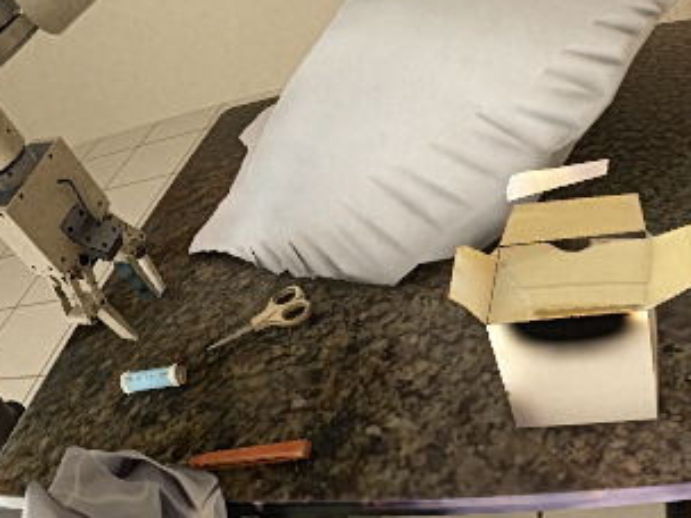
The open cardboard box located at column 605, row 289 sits 438 mm from the camera.
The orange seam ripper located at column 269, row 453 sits 556 mm from the camera.
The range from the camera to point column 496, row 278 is 482 mm.
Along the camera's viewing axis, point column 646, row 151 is 721 mm out.
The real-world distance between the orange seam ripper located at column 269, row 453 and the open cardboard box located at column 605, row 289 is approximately 277 mm.
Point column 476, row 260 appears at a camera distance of 483 mm.
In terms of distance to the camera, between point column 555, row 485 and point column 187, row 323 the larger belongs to point column 187, row 323.
